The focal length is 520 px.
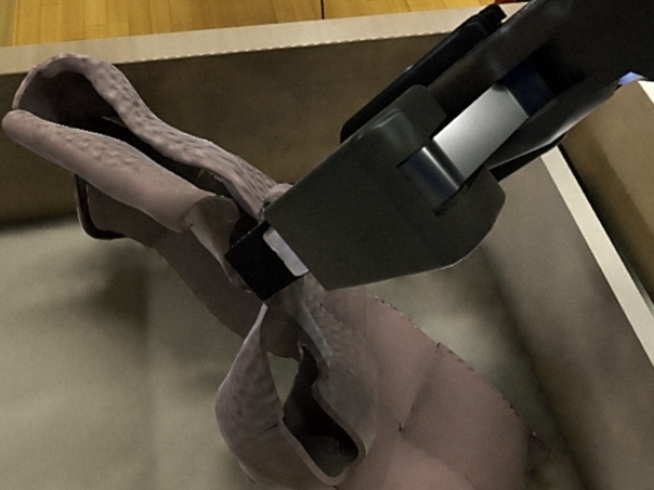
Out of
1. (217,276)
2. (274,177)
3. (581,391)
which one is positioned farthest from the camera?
(274,177)

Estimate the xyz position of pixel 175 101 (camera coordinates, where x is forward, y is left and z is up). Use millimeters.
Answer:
(278, 81, 78)

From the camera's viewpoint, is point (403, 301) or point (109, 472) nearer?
point (109, 472)

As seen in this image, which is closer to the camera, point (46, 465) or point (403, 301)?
point (46, 465)

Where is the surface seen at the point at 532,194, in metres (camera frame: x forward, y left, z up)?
(0.295, -0.114, 0.028)

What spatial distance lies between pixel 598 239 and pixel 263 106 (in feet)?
0.619

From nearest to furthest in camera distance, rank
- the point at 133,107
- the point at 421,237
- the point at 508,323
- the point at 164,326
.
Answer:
the point at 421,237 → the point at 133,107 → the point at 164,326 → the point at 508,323

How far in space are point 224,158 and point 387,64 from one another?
0.455 ft

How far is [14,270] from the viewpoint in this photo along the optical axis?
1.049ft

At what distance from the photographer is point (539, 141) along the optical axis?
97 mm

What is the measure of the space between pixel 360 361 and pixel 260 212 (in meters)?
0.084

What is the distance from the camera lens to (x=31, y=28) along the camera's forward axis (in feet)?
4.480

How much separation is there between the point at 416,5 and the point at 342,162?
1650 millimetres

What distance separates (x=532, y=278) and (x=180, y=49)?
9.07 inches

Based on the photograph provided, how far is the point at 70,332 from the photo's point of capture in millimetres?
305

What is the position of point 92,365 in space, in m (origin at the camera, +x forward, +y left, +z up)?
(0.298, 0.134, -0.069)

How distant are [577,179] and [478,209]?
319 millimetres

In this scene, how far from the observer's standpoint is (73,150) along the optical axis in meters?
0.190

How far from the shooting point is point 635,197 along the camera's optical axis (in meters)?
0.325

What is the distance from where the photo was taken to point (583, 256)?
262 millimetres

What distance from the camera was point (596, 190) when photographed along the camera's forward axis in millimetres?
356

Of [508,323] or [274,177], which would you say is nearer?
[508,323]

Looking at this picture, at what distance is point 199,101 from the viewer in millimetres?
282
